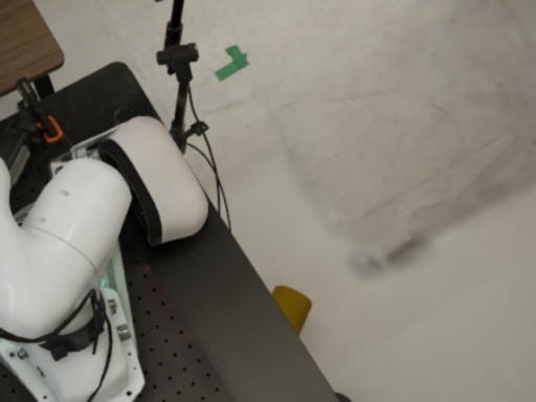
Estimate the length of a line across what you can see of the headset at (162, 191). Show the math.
True span: about 19.7 cm
Opposite edges: (110, 129), (196, 232)
Span in pixels = sqrt((196 - 110)^2 + (232 - 129)^2) = 134 px
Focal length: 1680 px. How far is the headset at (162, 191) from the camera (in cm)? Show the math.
Distance = focal length * true span / span in pixels = 1680 * 19.7 / 134 = 247.0 cm
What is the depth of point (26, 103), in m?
2.545
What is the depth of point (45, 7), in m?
3.442
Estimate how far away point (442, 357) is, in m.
3.272
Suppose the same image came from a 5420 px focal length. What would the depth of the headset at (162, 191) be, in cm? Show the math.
Distance = focal length * true span / span in pixels = 5420 * 19.7 / 134 = 796.8 cm
